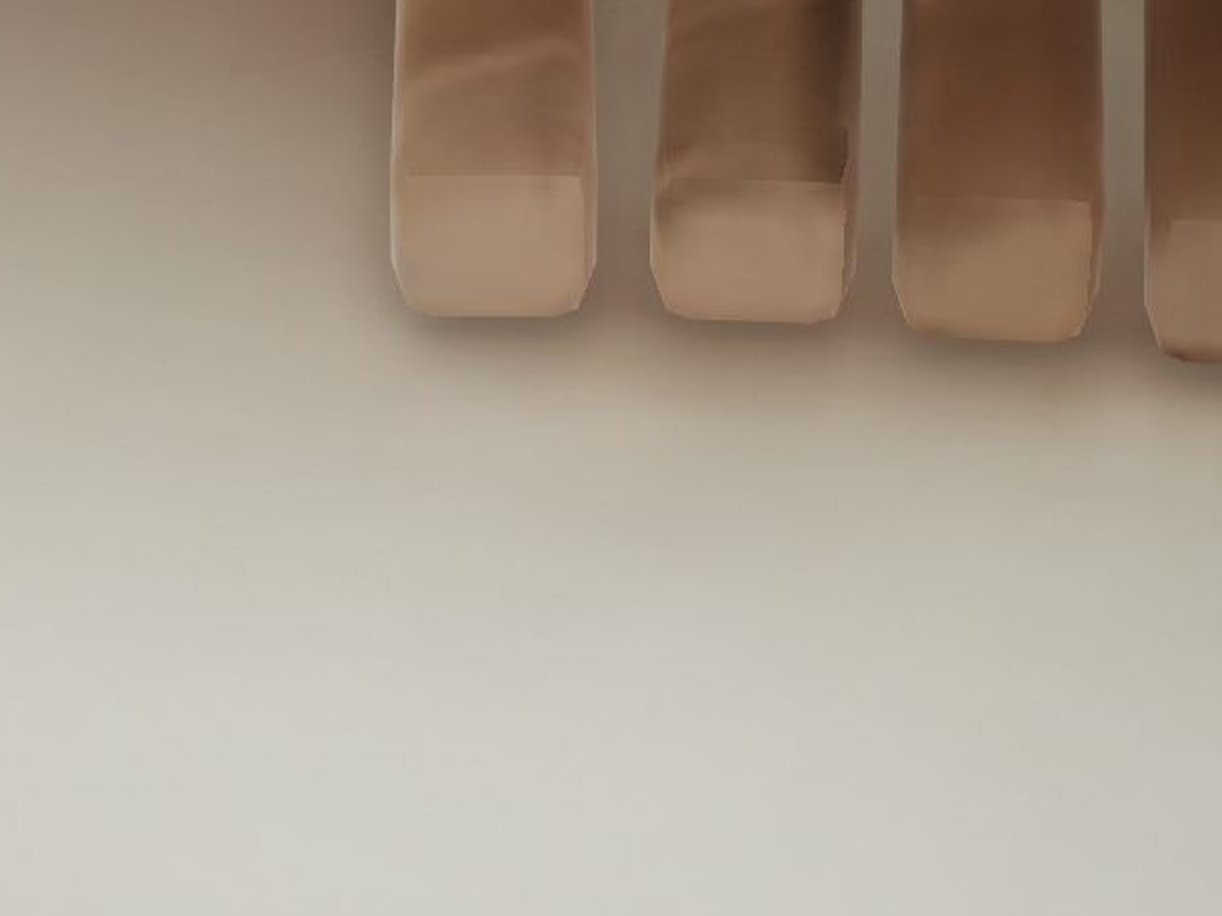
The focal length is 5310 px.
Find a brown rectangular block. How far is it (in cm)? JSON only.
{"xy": [485, 87], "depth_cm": 47.9}
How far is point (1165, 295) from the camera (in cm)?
46.7
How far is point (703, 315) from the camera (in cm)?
47.7
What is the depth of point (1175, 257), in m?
0.464
